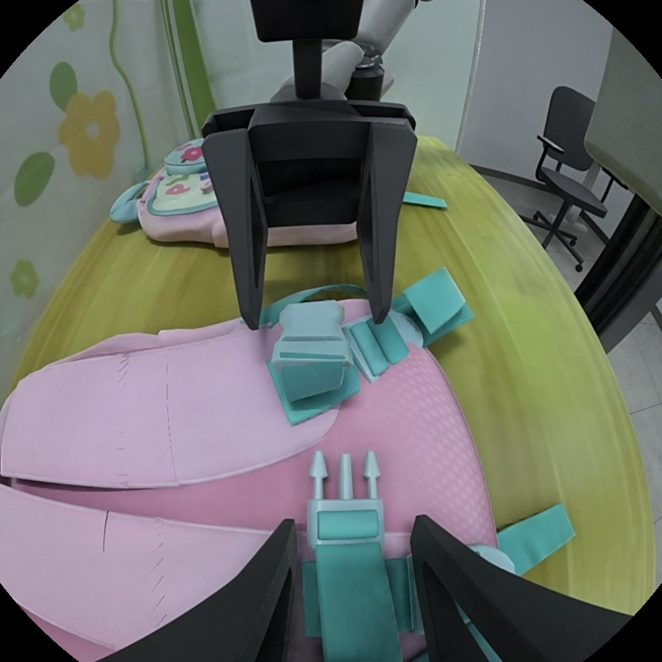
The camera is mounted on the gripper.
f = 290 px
Q: From where the camera is, is the surface at [146, 320] the more distant one compared to the surface at [85, 461]?
A) Yes
B) No
A: A
Q: depth from camera for the surface at [486, 369]
A) 682 mm
B) 88 mm
C) 174 mm
D) 345 mm
A: C
Q: What's the depth to the surface at [178, 357]?
A) 76 mm
B) 112 mm
A: B
Q: Is the surface at [330, 179] less than 300 mm out from the lens?
A) No
B) Yes
A: B
